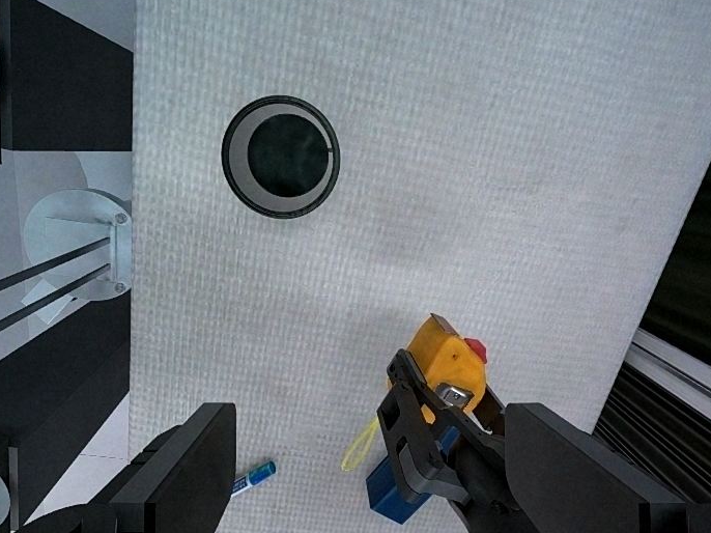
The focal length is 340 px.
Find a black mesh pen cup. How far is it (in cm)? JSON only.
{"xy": [269, 137], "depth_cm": 33.6}
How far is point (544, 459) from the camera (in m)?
0.069
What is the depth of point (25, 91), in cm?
33.1
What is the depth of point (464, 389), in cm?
25.3
